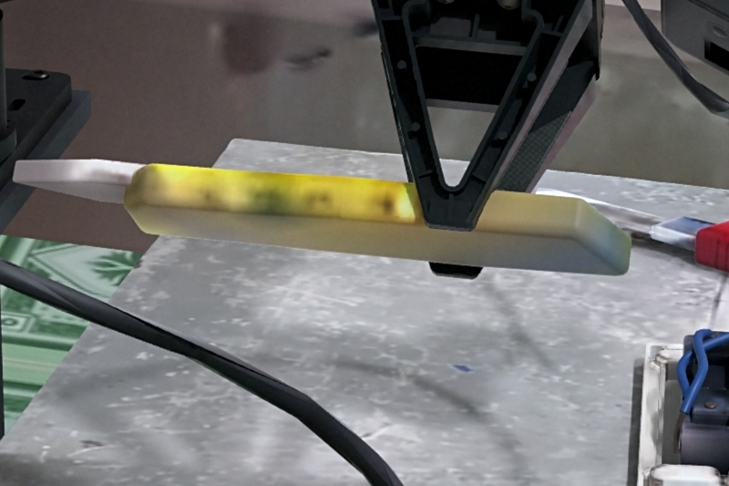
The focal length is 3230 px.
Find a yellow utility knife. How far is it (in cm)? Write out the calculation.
Location: (349, 222)
Opposite edges: (71, 194), (631, 239)
Size in the image = √((631 − 71)² + (239 − 194)²) = 562 px
Physical size ≈ 16.9 cm
Depth = focal length × physical size ÷ size in the image = 3230 × 16.9 ÷ 562 = 97.1 cm
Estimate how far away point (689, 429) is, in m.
1.090
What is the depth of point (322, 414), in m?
0.678
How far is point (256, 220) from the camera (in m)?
0.955
